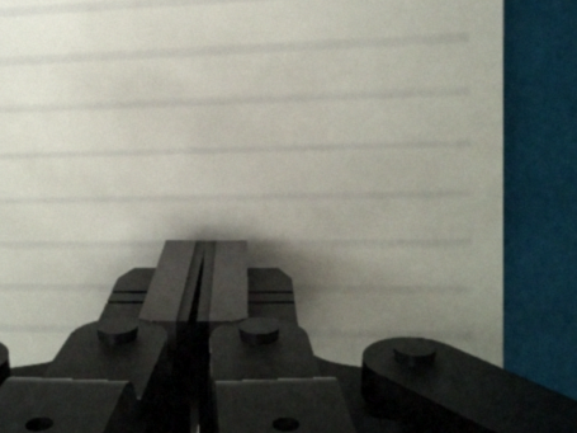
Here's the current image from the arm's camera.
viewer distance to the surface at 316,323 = 15.8 centimetres
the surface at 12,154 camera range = 15.9 centimetres
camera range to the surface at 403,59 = 14.3 centimetres
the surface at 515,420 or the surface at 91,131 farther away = the surface at 91,131
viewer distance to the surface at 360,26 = 14.2 centimetres
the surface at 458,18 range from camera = 14.0 centimetres
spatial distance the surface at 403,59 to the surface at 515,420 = 6.7 centimetres
